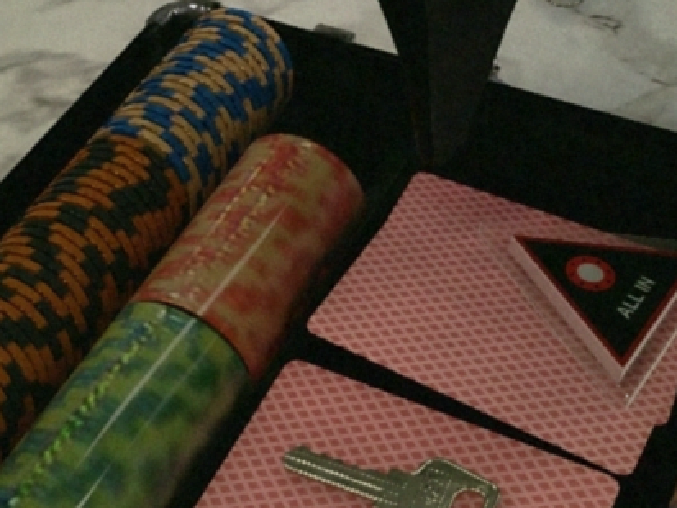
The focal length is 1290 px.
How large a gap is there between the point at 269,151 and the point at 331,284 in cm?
4.1

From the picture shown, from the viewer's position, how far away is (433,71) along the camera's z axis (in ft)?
1.016

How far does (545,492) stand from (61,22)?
271 millimetres

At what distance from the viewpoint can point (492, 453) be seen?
312mm

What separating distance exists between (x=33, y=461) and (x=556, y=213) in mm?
169

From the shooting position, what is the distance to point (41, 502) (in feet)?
0.930

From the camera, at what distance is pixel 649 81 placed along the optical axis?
1.451 ft

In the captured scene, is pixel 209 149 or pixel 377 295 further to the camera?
pixel 209 149

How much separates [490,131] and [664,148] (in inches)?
2.14

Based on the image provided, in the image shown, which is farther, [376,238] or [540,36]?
[540,36]

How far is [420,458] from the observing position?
312mm

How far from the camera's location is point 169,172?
360mm

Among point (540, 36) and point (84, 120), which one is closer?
point (84, 120)

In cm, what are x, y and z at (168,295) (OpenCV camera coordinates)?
(-4.2, 1.0, 32.2)

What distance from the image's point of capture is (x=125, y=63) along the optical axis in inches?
15.71

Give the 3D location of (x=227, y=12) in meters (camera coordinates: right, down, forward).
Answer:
(-0.035, -0.075, 0.400)

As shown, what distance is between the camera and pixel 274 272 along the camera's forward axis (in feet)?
1.095
